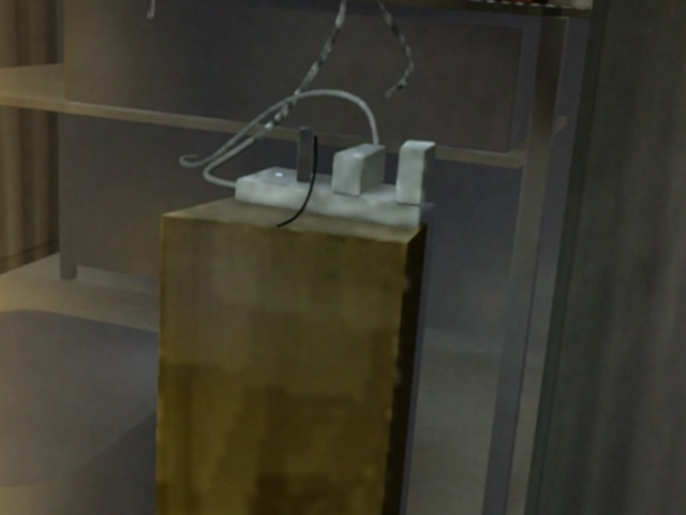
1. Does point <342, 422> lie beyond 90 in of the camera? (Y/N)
N
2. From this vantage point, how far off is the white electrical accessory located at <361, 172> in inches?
around 39.2 in
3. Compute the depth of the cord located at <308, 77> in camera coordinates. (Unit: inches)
around 43.3 in
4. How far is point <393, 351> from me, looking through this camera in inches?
around 38.1 in
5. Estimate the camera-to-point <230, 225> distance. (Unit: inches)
around 38.1 in
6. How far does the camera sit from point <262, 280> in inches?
around 38.4 in
